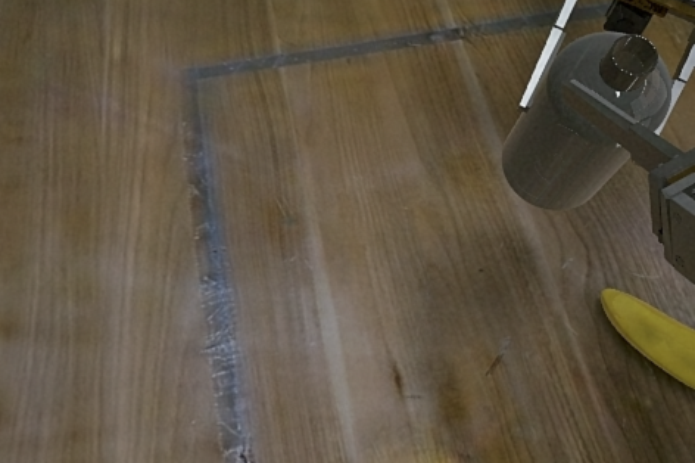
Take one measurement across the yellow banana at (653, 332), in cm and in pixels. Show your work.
Real size ≈ 3.3 cm
Edge pixels: (640, 352), (665, 314)
Apparent size = √((665 - 640)² + (352 - 314)²) = 45 px
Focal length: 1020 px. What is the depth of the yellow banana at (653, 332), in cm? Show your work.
Distance from the camera = focal length × real size / apparent size = 1020 × 3.3 / 45 = 74.8 cm
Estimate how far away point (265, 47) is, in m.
1.038
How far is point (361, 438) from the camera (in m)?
0.730
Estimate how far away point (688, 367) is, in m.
0.704
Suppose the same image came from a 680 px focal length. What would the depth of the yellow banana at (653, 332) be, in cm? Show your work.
Distance from the camera = focal length × real size / apparent size = 680 × 3.3 / 45 = 49.9 cm
